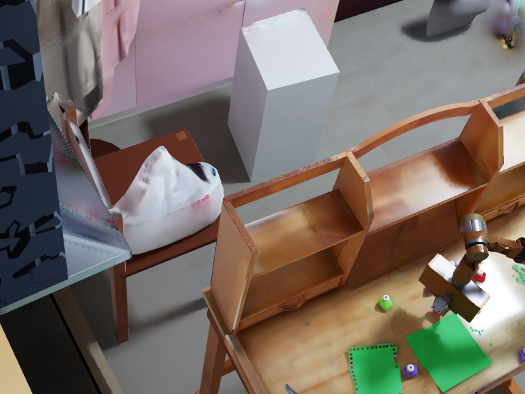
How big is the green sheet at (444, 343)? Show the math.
True size ≈ 15.2 cm
Edge pixels: (433, 324), (465, 378)
Size in pixels = √((465 − 433)² + (378 − 324)²) = 63 px
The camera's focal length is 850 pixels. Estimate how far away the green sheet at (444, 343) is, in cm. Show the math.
Distance = focal length × true size ÷ size in pixels = 850 × 15.2 ÷ 63 = 205.1 cm
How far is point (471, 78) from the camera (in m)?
3.586
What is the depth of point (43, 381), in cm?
260.8
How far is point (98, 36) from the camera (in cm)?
235.3
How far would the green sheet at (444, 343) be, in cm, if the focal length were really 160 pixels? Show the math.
Distance = focal length × true size ÷ size in pixels = 160 × 15.2 ÷ 63 = 38.6 cm
